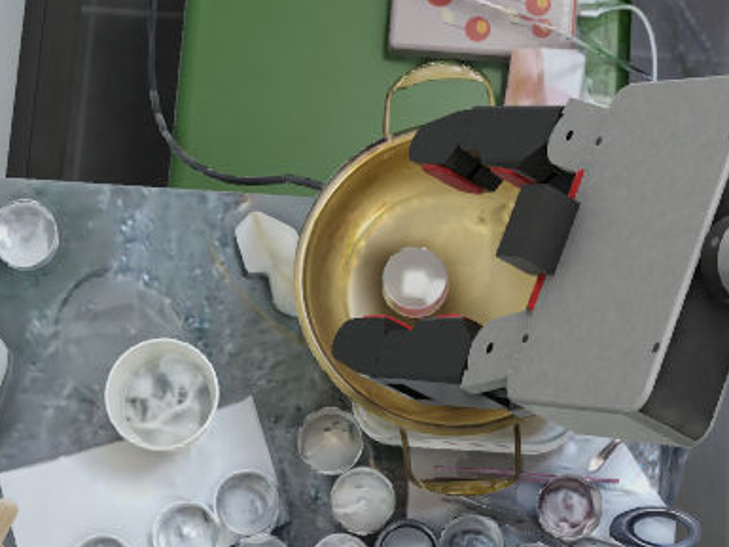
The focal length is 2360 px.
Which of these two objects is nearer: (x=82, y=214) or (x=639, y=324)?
(x=639, y=324)

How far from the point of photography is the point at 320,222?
1.442 meters

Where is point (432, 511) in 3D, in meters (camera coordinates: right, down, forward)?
(0.043, 0.151, 1.502)

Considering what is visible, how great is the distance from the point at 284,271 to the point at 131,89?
2.054 ft

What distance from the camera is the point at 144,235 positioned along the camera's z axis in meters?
1.544

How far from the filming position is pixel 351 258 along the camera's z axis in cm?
147.4

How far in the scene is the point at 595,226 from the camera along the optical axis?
3.848 ft

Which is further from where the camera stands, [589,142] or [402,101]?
[402,101]

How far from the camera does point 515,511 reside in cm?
149.7

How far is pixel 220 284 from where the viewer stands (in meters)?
1.537

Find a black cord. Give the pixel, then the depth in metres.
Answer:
(262, 178), 1.559 metres

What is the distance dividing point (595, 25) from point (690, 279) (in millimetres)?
718

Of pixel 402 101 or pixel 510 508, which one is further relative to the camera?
pixel 402 101

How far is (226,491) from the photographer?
150.6 centimetres

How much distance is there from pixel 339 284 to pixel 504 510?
179 millimetres

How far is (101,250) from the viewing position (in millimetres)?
1543

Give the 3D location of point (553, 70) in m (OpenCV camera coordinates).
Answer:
(0.140, -0.150, 1.742)

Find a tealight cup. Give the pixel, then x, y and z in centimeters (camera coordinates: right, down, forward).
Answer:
(336, 434), at (-1.8, 10.3, 151.3)

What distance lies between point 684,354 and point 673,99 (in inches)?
5.61
